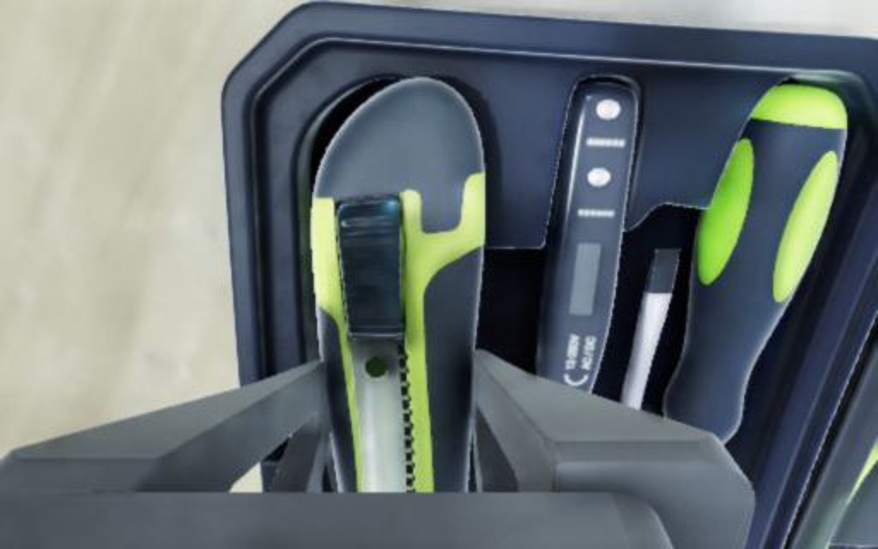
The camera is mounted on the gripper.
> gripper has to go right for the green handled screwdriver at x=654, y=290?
Yes.
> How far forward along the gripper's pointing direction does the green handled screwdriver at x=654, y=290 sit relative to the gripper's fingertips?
About 1.2 cm.
